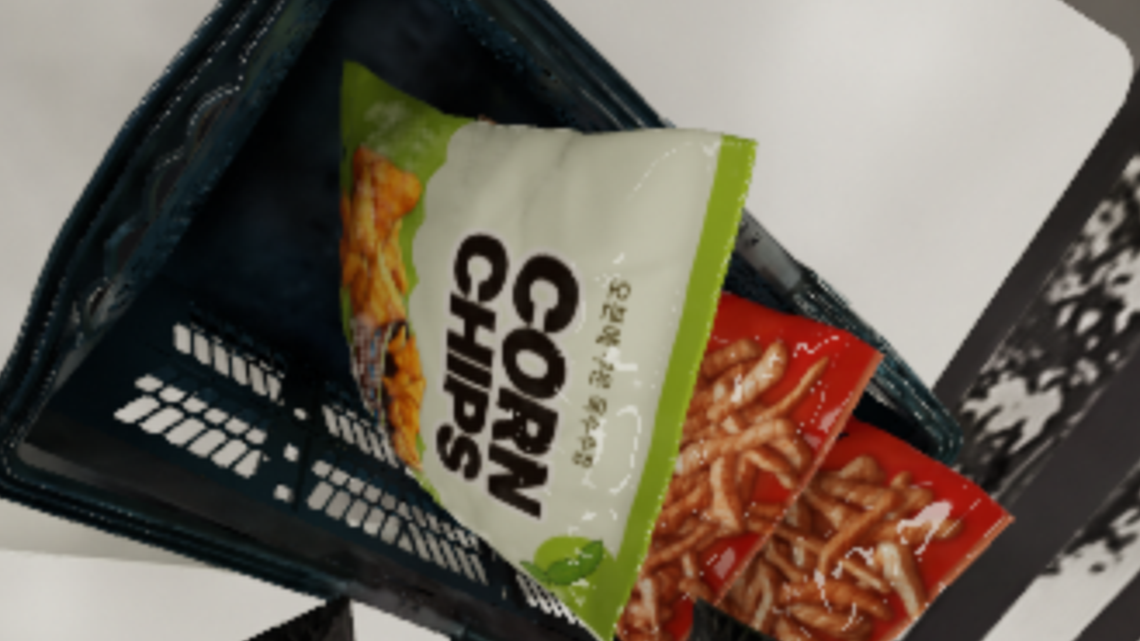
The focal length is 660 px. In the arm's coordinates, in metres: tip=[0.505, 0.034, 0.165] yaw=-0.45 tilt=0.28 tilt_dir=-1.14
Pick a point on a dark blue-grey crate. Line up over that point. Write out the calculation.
Dark blue-grey crate: at (161, 199)
Going straight down, the gripper lands at: (479, 422)
Gap right in the picture ≈ -0.079 m
Gap up in the picture ≈ 0.079 m
Picture right, in the arm's axes = (cos(yaw), sin(yaw)) = (cos(-0.45), sin(-0.45)) = (0.900, -0.435)
Picture up, in the arm's axes = (-sin(yaw), cos(yaw)) = (0.435, 0.900)
Move = gap right × picture right + gap up × picture up = -0.079 × (0.900, -0.435) + 0.079 × (0.435, 0.900) = (-0.037, 0.105) m
New position = tip + move = (0.505, 0.034) + (-0.037, 0.105) = (0.468, 0.139) m
Length of the move = √((-0.037)² + 0.105²) = 0.111 m
Lined up before moving (within 0.02 m)? 0.111 ≥ 0.02, so no
